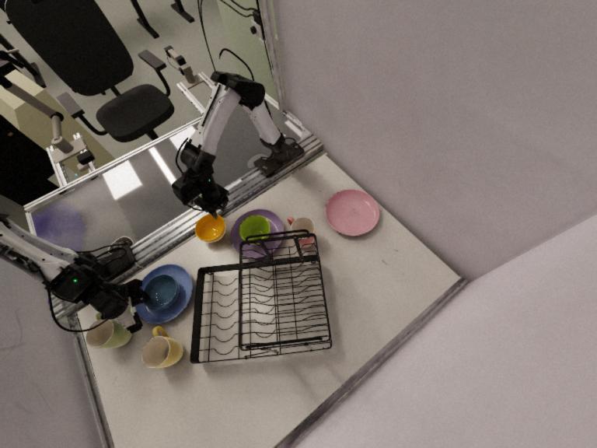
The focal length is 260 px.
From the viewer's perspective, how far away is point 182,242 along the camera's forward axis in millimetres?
1021

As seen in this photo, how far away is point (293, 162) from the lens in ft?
3.673

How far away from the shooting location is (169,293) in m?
0.898

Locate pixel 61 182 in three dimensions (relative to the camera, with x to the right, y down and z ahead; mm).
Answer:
(-1082, -190, 1193)

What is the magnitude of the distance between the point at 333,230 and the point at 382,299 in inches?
11.44

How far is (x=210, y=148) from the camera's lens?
723mm

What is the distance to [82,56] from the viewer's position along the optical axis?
5.519 feet

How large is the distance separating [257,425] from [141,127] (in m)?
1.857

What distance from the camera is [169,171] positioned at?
117.7cm

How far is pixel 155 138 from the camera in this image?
81.89 inches

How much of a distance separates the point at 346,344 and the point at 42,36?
91.25 inches

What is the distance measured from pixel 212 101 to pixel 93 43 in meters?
1.701

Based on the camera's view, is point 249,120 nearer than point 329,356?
No

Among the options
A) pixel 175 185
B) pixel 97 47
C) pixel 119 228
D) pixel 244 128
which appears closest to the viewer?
pixel 175 185

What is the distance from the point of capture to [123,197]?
112.8cm

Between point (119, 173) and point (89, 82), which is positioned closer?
point (119, 173)

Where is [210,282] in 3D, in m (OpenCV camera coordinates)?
(-0.309, 0.206, 0.915)
